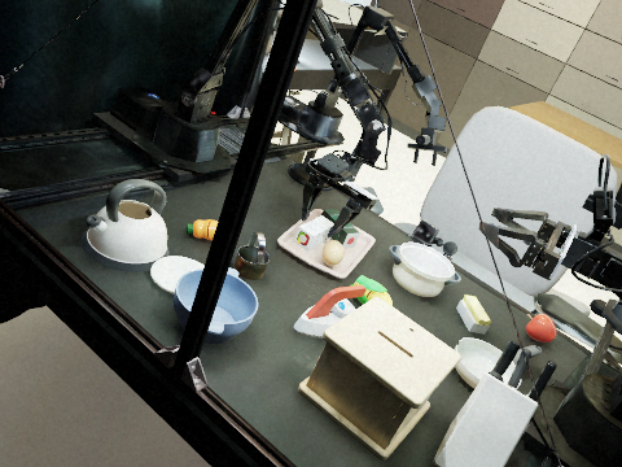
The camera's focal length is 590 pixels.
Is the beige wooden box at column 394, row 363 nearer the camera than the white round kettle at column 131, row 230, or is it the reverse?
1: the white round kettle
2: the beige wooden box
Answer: 2
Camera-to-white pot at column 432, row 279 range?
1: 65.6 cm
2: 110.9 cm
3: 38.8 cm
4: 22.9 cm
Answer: 2
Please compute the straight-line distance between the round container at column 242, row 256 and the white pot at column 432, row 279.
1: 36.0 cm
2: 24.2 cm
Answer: 1
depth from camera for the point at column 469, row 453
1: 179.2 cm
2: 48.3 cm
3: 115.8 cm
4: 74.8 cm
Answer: 4
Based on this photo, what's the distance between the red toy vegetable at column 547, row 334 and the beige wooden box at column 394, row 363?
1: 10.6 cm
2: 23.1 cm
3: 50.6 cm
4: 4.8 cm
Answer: 3
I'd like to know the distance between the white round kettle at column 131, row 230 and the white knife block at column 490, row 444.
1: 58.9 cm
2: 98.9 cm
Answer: 1
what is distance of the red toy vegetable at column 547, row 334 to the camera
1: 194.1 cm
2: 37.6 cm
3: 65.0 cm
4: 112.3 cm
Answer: 4
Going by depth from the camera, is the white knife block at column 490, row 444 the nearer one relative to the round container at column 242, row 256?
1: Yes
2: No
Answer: 1
